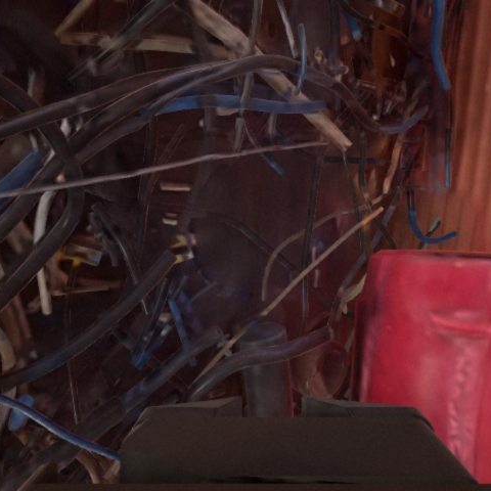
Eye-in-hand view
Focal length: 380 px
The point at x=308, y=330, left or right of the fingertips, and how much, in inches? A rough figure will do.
Right by 1 inch
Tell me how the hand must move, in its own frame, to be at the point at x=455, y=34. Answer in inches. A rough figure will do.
Right by 4 inches, then up by 8 inches, then forward by 2 inches
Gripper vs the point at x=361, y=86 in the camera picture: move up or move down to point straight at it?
Up
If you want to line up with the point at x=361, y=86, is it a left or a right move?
Right
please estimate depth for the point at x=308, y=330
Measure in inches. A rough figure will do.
8 inches
